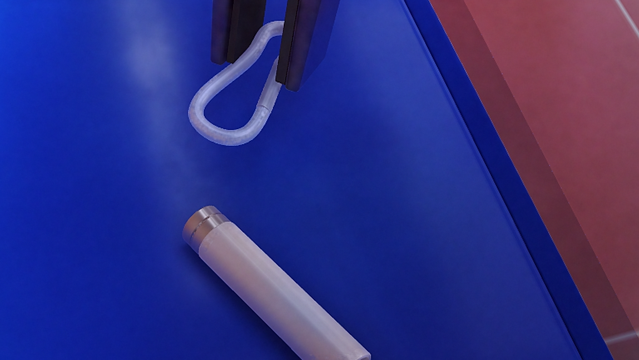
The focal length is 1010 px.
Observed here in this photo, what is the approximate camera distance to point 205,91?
27.8 centimetres

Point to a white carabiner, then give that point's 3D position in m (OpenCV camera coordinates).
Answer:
[267, 94], at (-0.014, -0.024, 0.278)

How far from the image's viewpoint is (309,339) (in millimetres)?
249

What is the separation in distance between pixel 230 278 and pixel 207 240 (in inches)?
0.47

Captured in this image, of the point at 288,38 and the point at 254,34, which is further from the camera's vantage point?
the point at 254,34

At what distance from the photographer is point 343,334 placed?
0.250m

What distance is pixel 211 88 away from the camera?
0.914 ft

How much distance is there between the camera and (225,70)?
282 mm

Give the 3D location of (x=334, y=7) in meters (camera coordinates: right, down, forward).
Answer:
(0.004, -0.048, 0.278)

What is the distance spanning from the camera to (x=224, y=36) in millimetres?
276

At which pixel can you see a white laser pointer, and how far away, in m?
[323, 341], 0.248 m

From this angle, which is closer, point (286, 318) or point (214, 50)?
point (286, 318)

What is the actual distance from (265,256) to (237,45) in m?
0.060

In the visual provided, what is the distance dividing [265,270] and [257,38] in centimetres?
7.0

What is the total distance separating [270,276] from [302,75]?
0.184 ft

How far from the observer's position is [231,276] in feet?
0.858

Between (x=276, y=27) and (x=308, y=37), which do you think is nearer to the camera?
(x=308, y=37)

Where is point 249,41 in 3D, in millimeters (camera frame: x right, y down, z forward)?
(-20, -40, 287)

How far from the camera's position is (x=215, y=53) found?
0.279m
